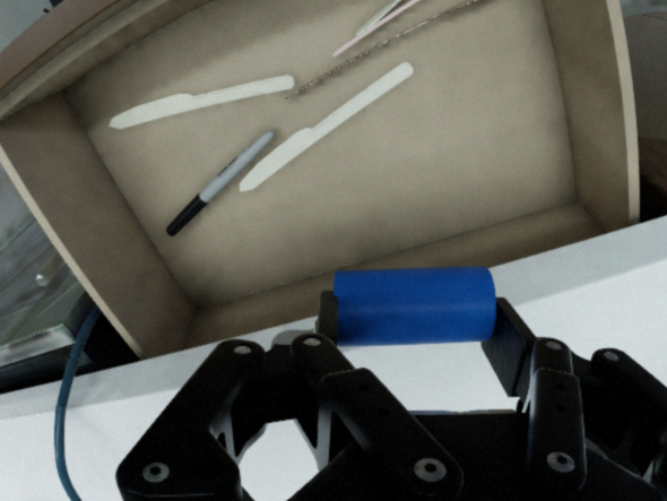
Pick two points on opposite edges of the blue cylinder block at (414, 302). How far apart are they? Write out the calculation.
Physical span ≈ 2.8 cm
Edge pixels: (413, 268), (416, 344)
Span in the image = √((416 − 413)² + (344 − 268)²) = 76 px
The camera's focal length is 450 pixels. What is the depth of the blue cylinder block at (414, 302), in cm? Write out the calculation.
Distance = focal length × physical span ÷ span in the image = 450 × 2.8 ÷ 76 = 16.6 cm
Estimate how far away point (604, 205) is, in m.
0.29
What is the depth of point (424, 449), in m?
0.08
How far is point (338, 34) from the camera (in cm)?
29.5
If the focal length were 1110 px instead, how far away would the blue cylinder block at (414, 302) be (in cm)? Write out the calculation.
Distance = focal length × physical span ÷ span in the image = 1110 × 2.8 ÷ 76 = 40.9 cm
